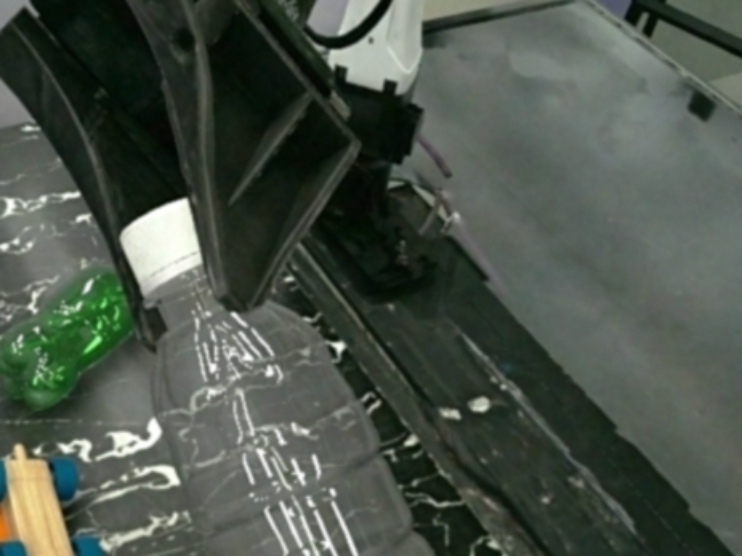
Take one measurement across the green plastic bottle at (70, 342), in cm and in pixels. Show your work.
True size ≈ 5.6 cm
Edge pixels: (41, 306), (90, 366)
Apparent size = √((90 − 41)² + (366 − 306)²) = 77 px
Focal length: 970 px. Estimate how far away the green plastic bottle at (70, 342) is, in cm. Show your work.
Distance = focal length × true size / apparent size = 970 × 5.6 / 77 = 70.5 cm
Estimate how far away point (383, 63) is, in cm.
71.6
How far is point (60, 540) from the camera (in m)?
0.608
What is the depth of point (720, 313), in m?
0.859
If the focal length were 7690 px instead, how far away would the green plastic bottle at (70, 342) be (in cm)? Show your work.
Distance = focal length × true size / apparent size = 7690 × 5.6 / 77 = 559.3 cm
